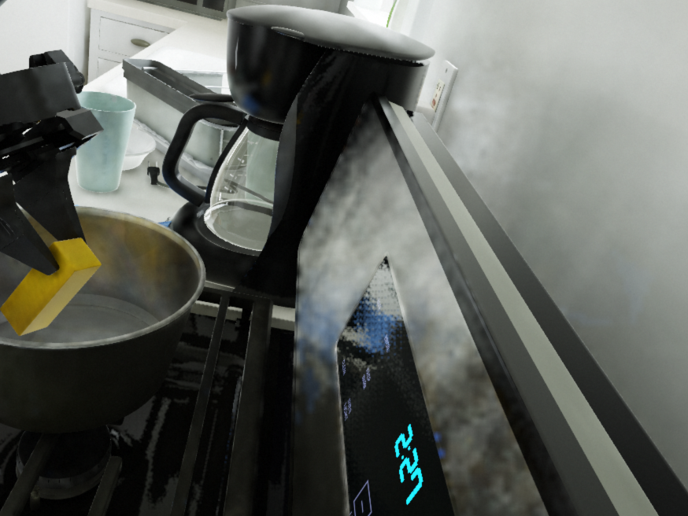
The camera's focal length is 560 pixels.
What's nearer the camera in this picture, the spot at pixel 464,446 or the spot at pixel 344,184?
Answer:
spot at pixel 464,446
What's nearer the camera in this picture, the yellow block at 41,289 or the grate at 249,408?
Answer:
yellow block
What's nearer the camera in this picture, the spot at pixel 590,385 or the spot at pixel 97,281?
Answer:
spot at pixel 590,385
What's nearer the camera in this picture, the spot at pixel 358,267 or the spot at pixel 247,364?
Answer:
spot at pixel 358,267
